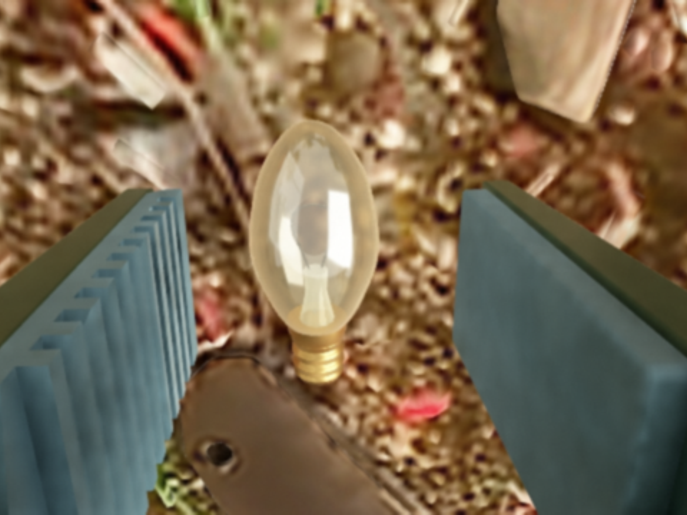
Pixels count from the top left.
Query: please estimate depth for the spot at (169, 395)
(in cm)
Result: 6.9 cm
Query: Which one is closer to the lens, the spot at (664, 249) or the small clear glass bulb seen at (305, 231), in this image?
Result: The small clear glass bulb seen at (305, 231)
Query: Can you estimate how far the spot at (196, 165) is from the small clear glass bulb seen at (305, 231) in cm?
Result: 2.8 cm
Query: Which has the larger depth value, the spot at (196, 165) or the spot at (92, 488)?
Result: The spot at (196, 165)
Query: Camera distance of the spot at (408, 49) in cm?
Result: 9.7 cm
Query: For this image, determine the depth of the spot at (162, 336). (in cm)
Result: 6.7 cm
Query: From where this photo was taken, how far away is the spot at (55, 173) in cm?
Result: 9.9 cm
